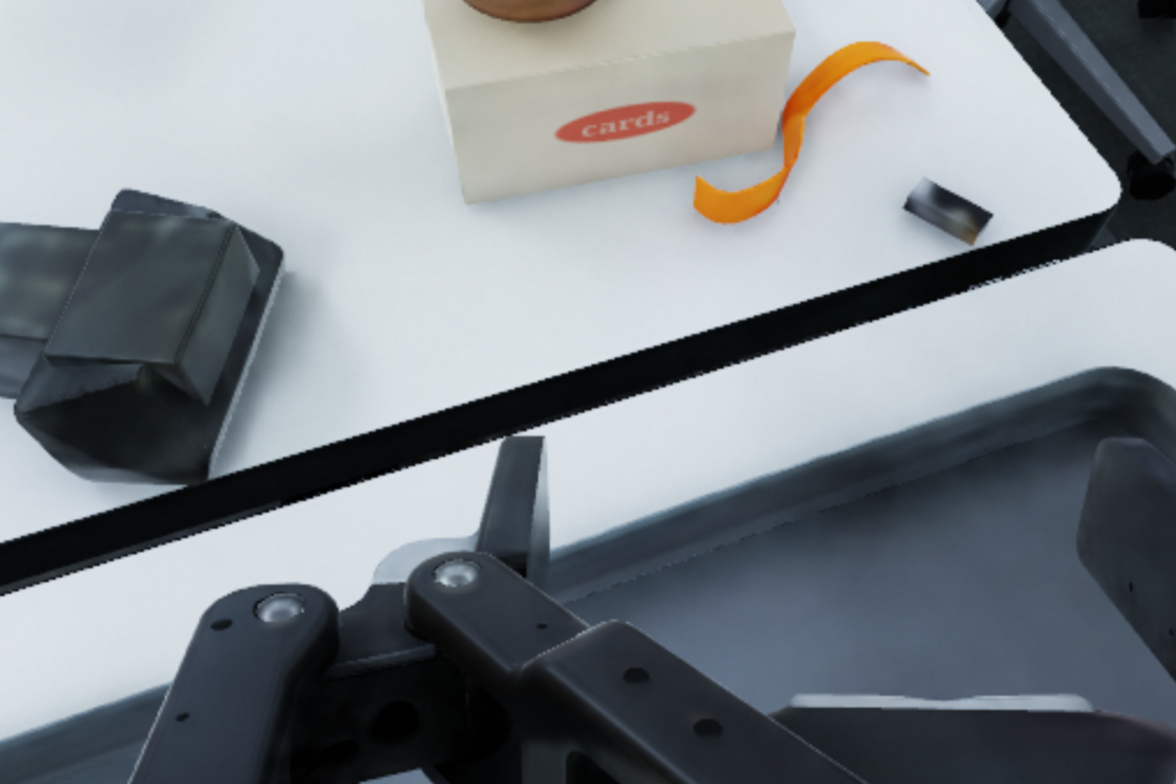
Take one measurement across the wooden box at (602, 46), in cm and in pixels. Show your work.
Physical span ≈ 13.3 cm
Edge pixels: (436, 77), (786, 13)
Apparent span = √((786 - 436)² + (77 - 13)²) = 356 px
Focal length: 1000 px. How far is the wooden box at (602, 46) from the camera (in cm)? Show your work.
Distance from the camera = focal length × physical span / apparent span = 1000 × 13.3 / 356 = 37.4 cm
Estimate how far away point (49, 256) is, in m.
0.335
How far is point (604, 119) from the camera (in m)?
0.387
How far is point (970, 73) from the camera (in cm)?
45.3
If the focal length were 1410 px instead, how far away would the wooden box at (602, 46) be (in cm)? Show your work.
Distance from the camera = focal length × physical span / apparent span = 1410 × 13.3 / 356 = 52.7 cm
